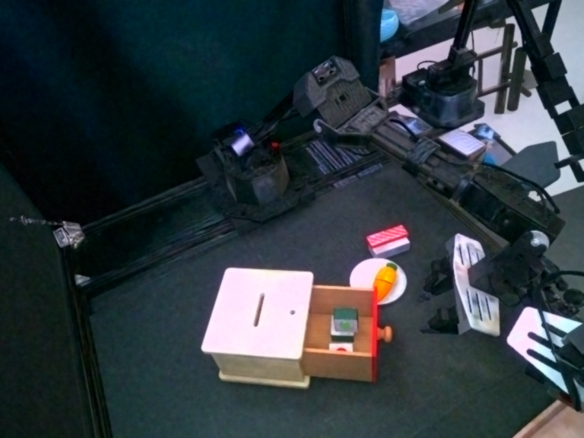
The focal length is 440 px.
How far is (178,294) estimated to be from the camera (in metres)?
0.859

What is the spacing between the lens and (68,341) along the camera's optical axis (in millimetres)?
763

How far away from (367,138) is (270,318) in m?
0.301

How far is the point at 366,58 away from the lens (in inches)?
44.47

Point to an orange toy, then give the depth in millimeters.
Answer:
[388, 273], 781 millimeters

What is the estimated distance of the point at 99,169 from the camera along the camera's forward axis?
95.1cm

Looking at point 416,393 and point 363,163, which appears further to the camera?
point 363,163

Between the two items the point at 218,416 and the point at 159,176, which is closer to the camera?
the point at 218,416

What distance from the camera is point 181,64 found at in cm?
95.4

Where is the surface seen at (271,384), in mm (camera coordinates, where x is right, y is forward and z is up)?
(-32, 703, -263)

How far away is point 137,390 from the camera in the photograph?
0.736m

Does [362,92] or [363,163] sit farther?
[363,163]

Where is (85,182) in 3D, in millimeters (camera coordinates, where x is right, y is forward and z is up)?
(-444, 952, 78)

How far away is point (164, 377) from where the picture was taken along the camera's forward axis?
2.444ft

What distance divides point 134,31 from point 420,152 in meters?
0.622

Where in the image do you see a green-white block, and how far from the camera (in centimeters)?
[347,321], 68.8 centimeters

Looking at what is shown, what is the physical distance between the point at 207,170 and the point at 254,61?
27.0 centimetres

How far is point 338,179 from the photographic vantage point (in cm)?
101.2

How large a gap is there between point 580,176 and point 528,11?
308 mm

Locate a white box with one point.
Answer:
(258, 347)
